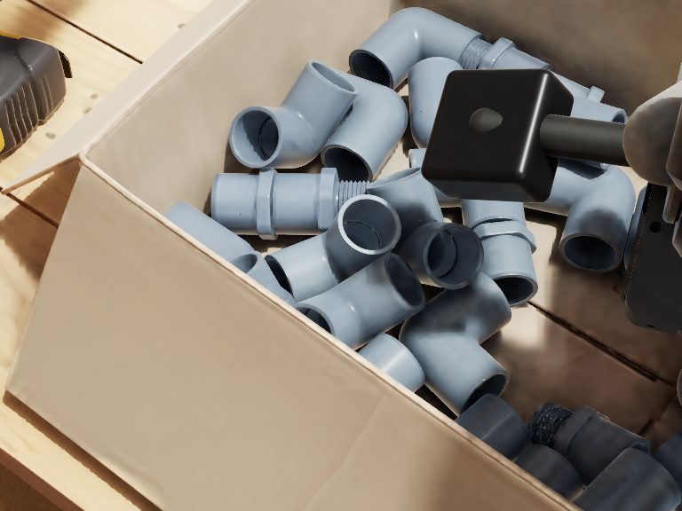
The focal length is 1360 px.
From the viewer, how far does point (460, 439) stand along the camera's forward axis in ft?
1.40

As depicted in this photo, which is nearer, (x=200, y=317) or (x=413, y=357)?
(x=200, y=317)

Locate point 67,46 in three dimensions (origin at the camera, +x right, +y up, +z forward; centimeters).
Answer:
(-13.4, 10.3, 66.8)

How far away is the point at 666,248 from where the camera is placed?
44.8cm

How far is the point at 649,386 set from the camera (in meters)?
0.54

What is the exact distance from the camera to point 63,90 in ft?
2.09

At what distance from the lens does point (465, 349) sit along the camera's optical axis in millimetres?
522

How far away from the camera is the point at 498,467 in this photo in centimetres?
42.1

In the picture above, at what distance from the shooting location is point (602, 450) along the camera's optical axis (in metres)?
0.49

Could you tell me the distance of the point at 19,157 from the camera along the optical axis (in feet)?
2.05

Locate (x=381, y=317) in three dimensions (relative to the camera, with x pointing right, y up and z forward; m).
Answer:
(0.016, -0.024, 0.524)

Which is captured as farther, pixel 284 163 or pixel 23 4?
pixel 23 4

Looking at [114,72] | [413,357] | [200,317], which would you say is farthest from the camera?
[114,72]

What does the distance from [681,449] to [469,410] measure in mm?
78

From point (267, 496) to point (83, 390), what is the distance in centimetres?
8.8

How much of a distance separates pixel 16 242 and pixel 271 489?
188 mm
